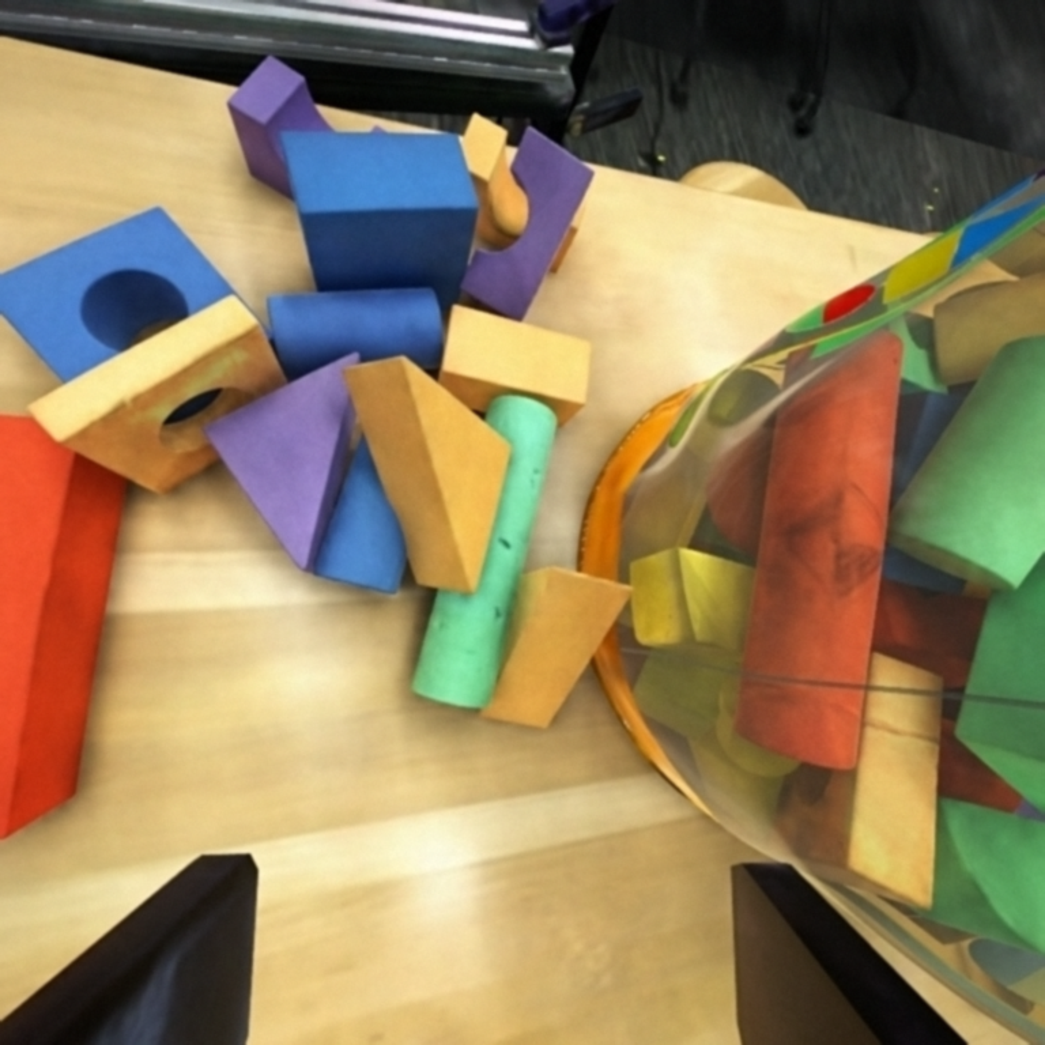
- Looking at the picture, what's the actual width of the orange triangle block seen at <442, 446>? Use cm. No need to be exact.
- I'd put it at 6 cm.
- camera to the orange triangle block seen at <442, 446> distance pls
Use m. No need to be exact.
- That's 0.19 m.
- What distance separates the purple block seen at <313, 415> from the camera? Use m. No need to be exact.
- The camera is 0.21 m from the purple block seen at <313, 415>.
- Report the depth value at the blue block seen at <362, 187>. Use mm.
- It's 193 mm away.
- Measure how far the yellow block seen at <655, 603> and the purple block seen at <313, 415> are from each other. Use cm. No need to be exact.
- Looks like 17 cm.
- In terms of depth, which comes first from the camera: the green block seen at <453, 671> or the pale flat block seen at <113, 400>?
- The pale flat block is closer.
